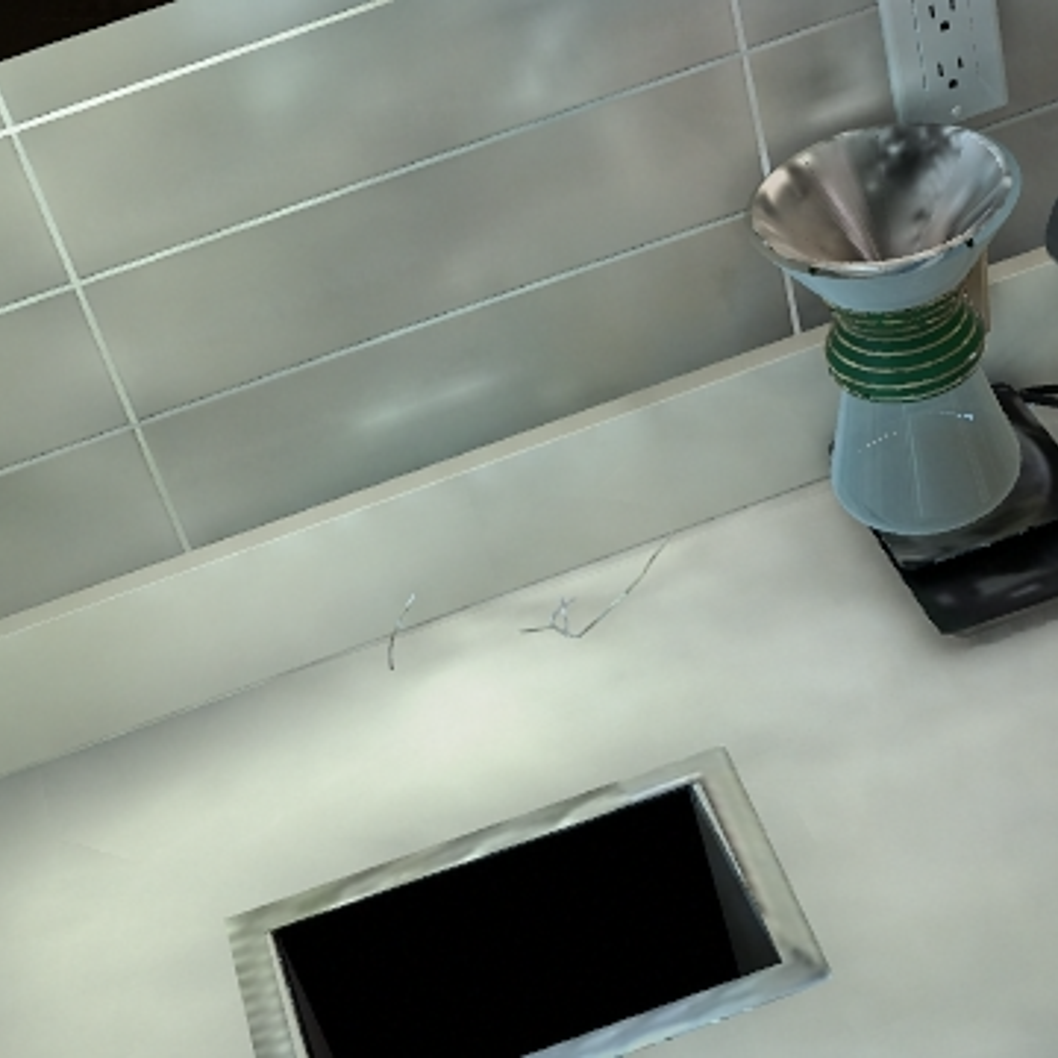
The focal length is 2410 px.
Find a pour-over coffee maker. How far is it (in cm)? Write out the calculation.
Location: (921, 412)
Edge pixels: (881, 123), (881, 528)
Apparent span = 528 - 123 = 405 px
Real span ≈ 24.0 cm
Distance = focal length · real span / apparent span = 2410 · 24.0 / 405 = 142.8 cm
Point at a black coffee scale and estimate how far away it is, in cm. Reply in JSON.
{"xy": [1035, 545], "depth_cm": 144.5}
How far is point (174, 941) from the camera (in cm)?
139.1
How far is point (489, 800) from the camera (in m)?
1.42
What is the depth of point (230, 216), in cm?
137.0
